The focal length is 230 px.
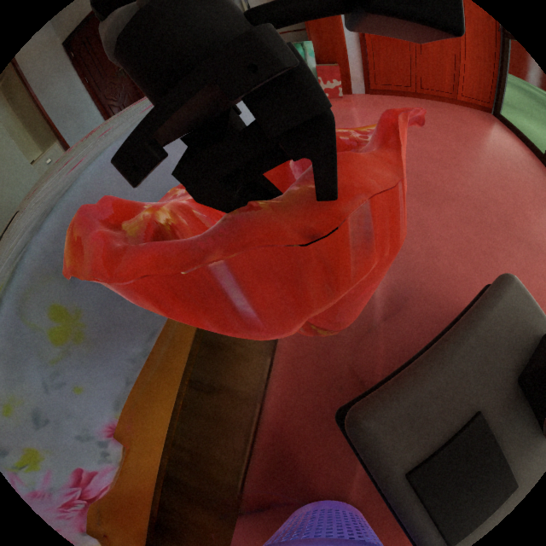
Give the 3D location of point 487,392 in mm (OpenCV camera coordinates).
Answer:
(333, 185, 216)

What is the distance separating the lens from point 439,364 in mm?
270

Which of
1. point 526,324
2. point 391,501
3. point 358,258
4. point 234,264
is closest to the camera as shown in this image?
point 234,264

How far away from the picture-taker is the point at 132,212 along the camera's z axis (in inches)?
6.21

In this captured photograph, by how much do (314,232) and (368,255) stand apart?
0.051 meters

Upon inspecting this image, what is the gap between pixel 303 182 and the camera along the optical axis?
0.108 metres

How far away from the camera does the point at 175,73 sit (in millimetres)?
53

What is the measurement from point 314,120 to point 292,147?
13 millimetres

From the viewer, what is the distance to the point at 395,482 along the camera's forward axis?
0.198 metres

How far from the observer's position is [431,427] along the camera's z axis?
0.735ft

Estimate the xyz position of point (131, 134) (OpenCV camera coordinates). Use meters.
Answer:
(-0.041, -0.040, 0.050)

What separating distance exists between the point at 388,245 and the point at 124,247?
6.32 inches

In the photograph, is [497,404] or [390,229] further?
[497,404]

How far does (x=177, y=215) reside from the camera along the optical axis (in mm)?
170

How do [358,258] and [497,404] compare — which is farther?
[497,404]

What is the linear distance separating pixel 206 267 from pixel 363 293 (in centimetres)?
17.4

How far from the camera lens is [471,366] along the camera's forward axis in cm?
24.8
